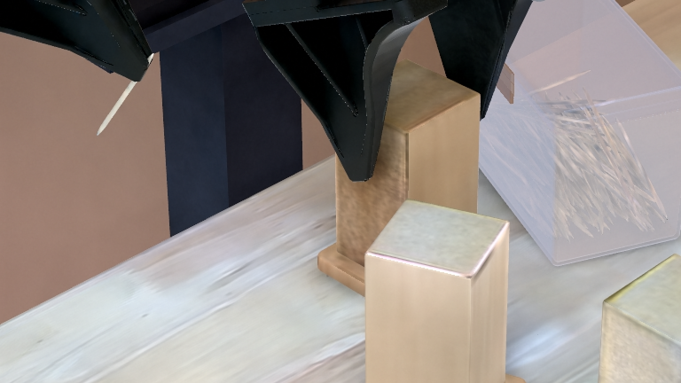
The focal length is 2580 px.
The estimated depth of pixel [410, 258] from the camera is 96 cm.
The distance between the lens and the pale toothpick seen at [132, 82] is 98 cm.
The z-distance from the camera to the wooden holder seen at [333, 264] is 109 cm.
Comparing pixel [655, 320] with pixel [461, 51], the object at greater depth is pixel [461, 51].
